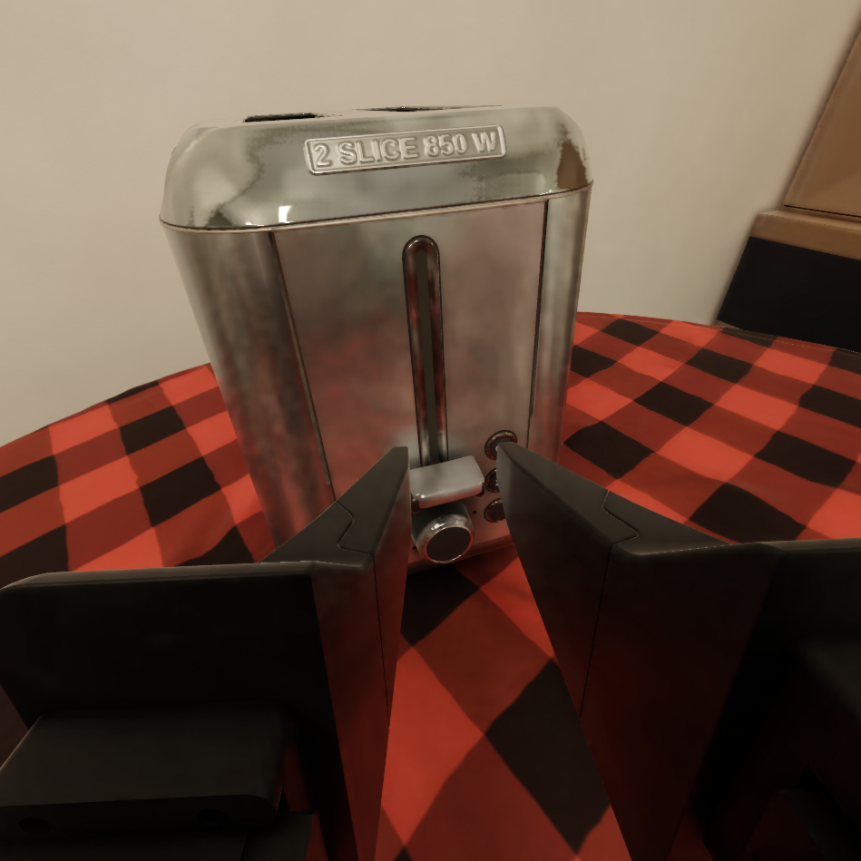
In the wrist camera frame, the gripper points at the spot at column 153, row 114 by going up.
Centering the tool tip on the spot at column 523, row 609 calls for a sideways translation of 4.0 centimetres right.
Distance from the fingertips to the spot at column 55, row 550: 25.1 centimetres.
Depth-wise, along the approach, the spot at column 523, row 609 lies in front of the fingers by 4.4 centimetres.
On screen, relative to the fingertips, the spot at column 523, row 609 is lower.
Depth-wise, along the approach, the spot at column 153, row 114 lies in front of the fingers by 33.0 centimetres.
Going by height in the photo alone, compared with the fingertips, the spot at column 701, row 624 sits lower.
